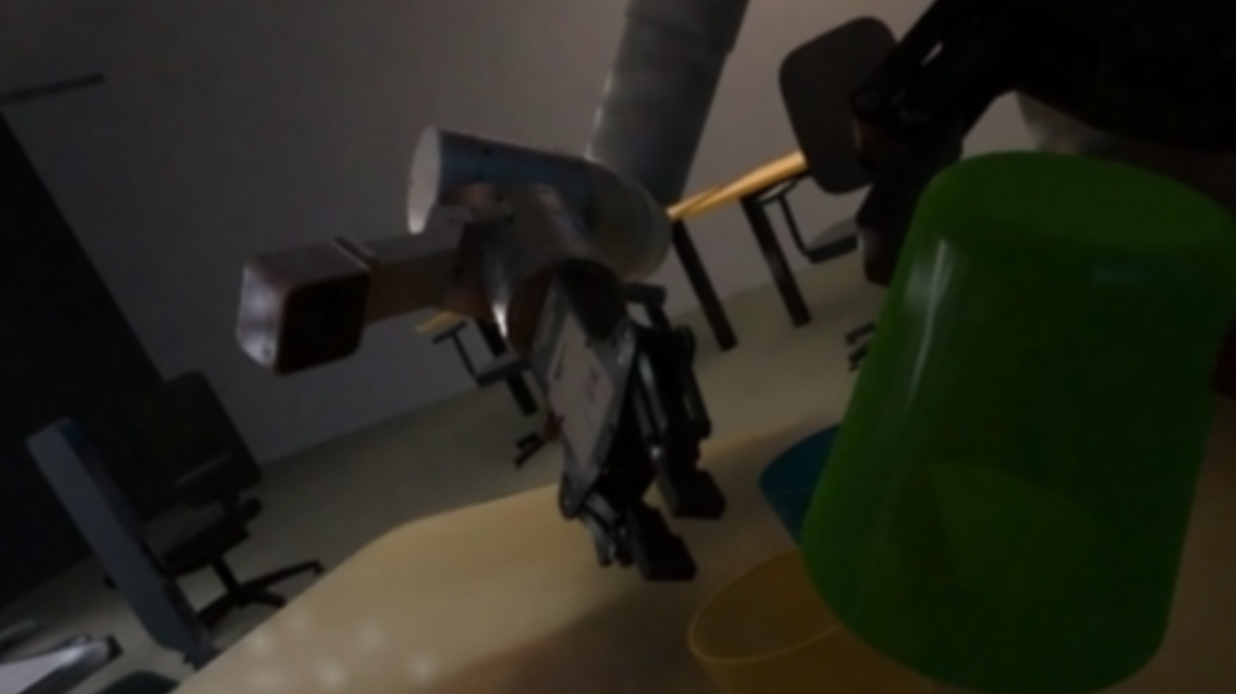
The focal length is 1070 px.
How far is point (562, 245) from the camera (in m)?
0.47
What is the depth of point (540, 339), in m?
0.47
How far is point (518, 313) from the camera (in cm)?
46.3
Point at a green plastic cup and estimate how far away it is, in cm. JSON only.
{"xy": [1017, 397], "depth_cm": 18.0}
